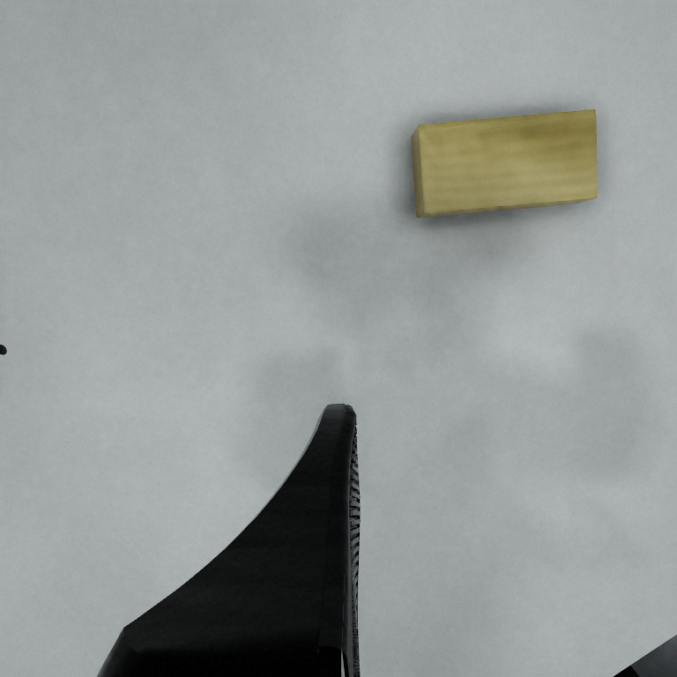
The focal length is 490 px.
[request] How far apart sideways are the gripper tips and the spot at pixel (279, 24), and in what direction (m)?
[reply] Maybe 0.067 m left.
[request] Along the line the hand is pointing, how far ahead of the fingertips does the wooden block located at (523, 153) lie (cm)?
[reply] 7.6 cm or so.
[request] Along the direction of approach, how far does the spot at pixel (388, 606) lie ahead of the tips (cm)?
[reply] The spot at pixel (388, 606) is 3.7 cm ahead.
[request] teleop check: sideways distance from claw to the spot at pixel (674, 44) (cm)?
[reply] 6.9 cm right, more or less.
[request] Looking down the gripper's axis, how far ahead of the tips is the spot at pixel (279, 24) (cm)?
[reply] Looks like 10.0 cm.
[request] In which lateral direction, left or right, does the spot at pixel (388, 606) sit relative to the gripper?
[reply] Going by the photo, left.
